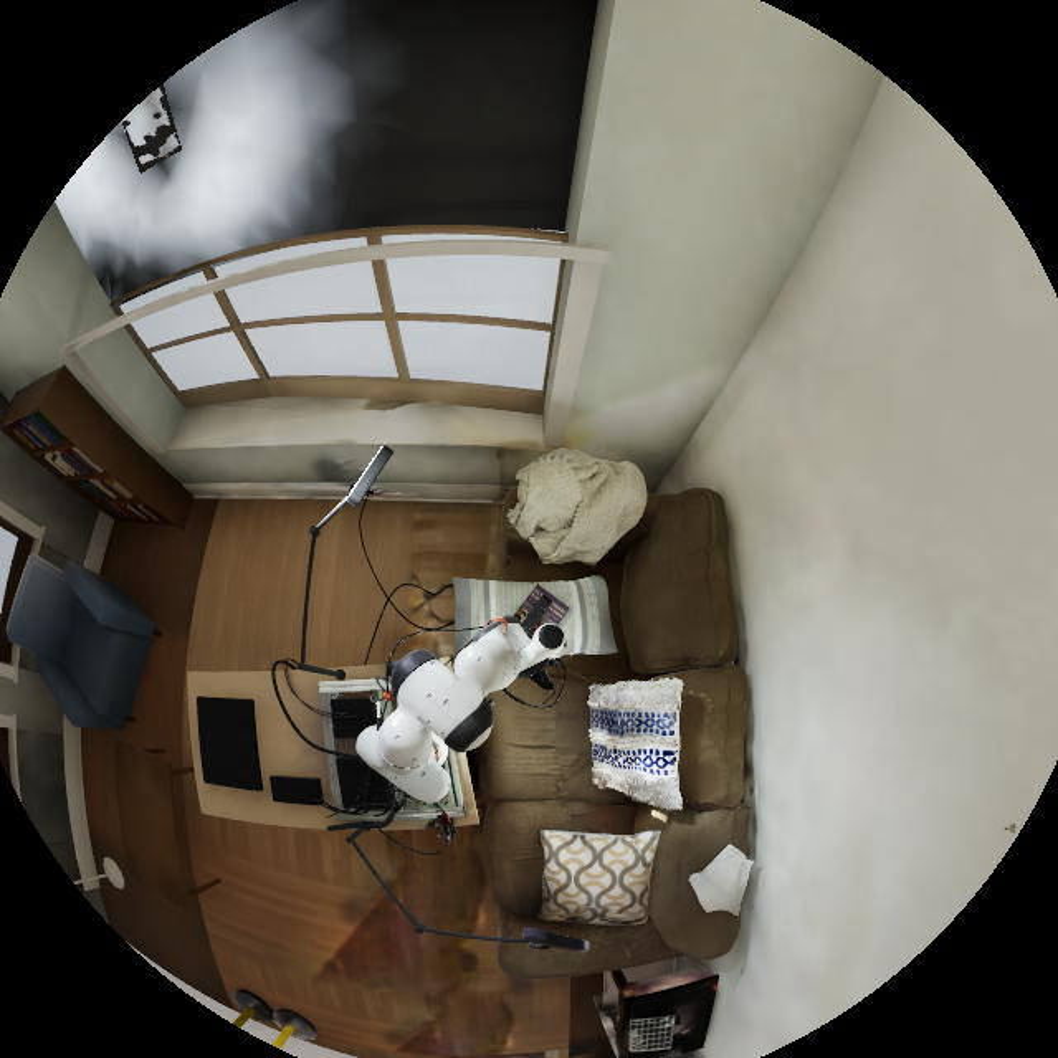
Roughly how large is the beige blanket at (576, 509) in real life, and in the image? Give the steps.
Actual size ≈ 48.7 cm
Edge pixels: (517, 497), (636, 523)
Size in the image = √((636 − 517)² + (523 − 497)²) = 122 px
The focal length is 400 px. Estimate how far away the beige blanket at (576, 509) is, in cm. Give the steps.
Depth = focal length × actual size ÷ size in the image = 400 × 48.7 ÷ 122 = 159.7 cm
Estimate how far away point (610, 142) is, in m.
0.64
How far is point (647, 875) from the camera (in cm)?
104.1
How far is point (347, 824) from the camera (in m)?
1.00
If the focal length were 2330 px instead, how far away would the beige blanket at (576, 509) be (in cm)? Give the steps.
Depth = focal length × actual size ÷ size in the image = 2330 × 48.7 ÷ 122 = 930.1 cm
